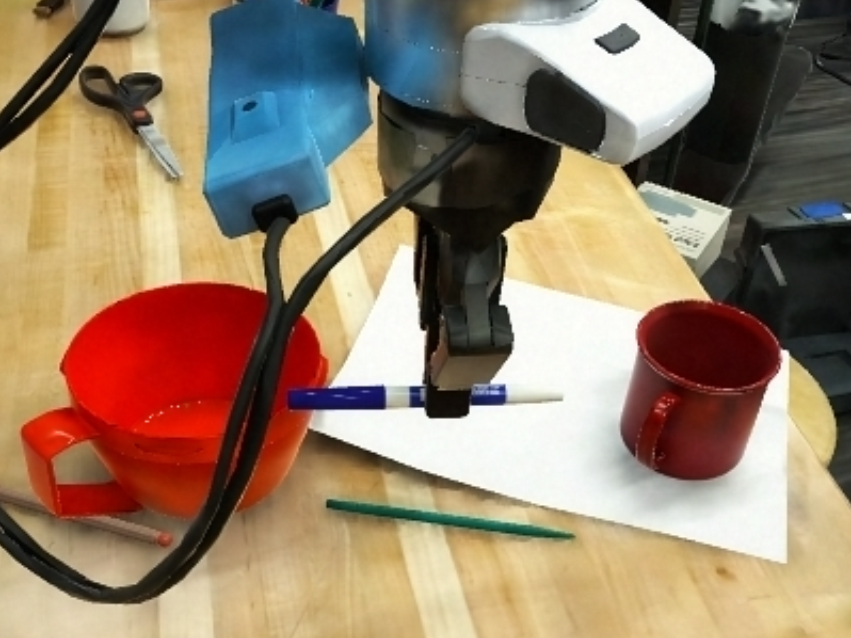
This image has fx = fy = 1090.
### What is the length of the small dark red cup located at (681, 393) at its widest or tallest, whichever is longer?
About 114 mm, I think.

### Find the true width of the small dark red cup located at (681, 393).
That'd be about 80 mm.

### I want to know how far the small dark red cup located at (681, 393) is from the camera.
Its depth is about 636 mm.

